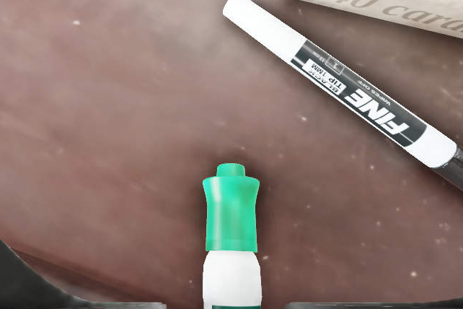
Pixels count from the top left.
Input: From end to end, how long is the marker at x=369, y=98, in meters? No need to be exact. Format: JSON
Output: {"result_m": 0.09}
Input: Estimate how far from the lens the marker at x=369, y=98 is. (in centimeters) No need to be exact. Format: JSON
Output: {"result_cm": 11}
